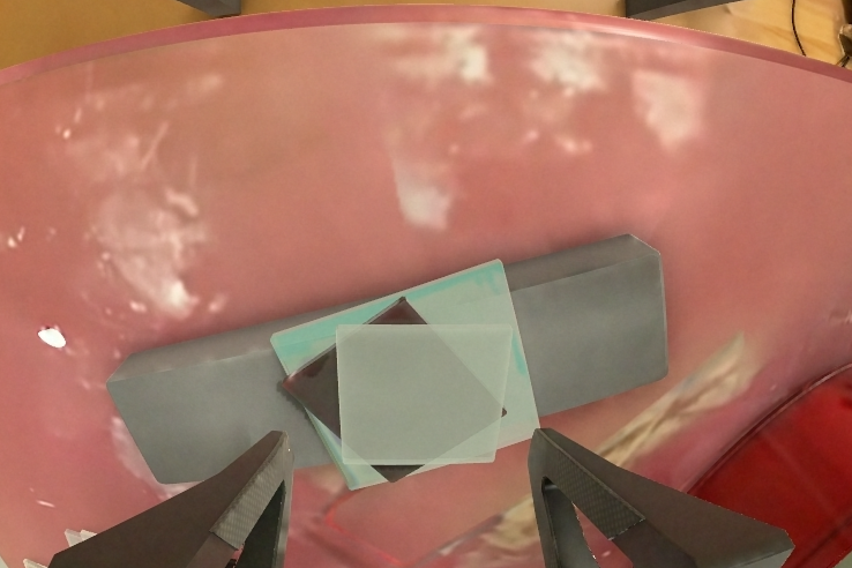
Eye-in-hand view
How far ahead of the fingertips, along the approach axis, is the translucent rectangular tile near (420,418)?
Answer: 2.2 cm
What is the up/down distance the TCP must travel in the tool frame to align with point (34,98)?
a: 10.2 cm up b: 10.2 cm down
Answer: a
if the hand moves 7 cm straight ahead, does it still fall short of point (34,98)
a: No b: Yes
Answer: a
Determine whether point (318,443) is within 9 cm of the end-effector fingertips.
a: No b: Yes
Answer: b
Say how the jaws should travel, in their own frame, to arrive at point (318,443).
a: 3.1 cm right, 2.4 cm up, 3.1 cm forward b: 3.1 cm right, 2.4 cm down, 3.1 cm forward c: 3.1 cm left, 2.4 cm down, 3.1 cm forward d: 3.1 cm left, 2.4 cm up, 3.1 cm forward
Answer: c
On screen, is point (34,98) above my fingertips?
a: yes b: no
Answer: a
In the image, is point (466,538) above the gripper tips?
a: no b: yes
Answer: a
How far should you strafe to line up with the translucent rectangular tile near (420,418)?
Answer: 0.4 cm right
